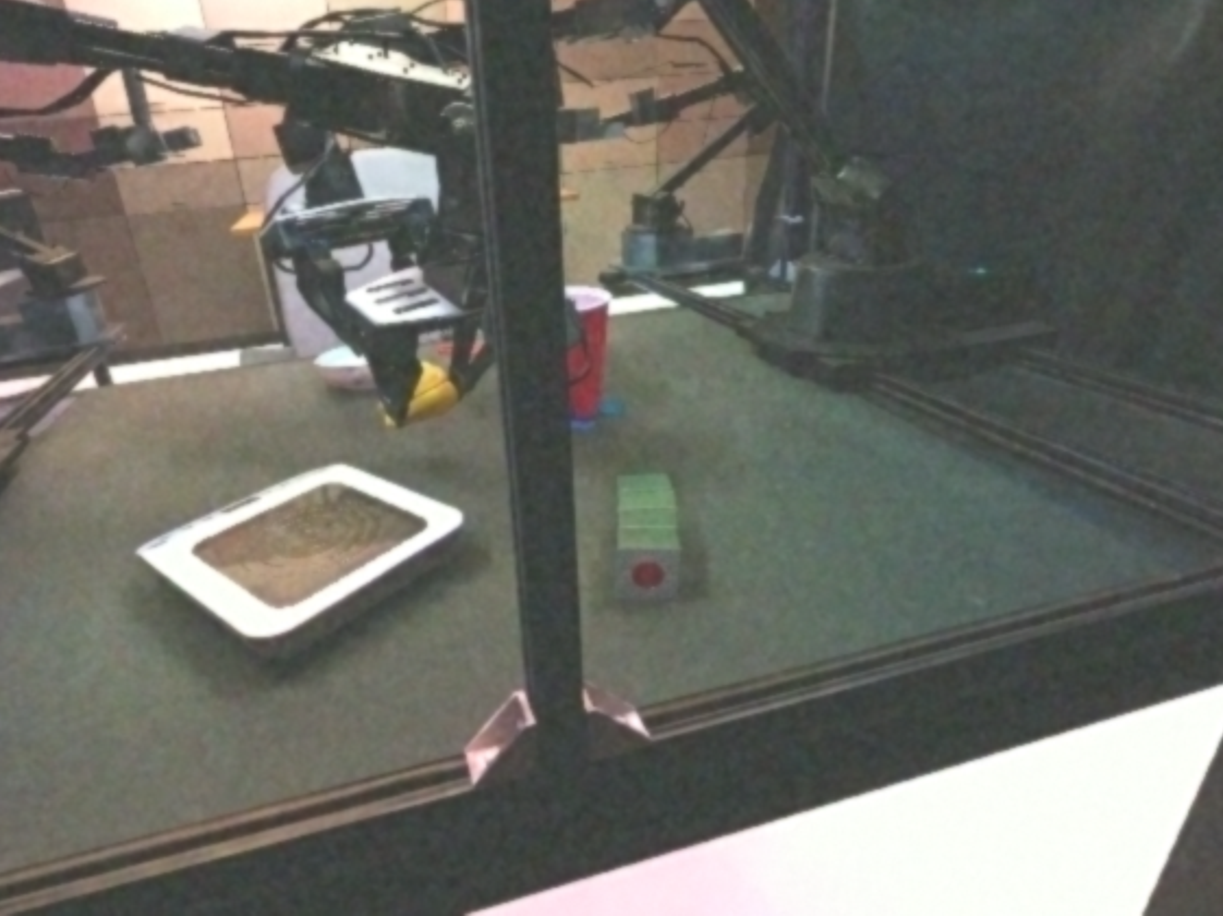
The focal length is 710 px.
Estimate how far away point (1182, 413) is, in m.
0.580
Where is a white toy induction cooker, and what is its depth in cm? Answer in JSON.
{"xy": [282, 600], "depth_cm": 38.7}
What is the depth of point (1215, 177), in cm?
54.4
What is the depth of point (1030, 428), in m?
0.546
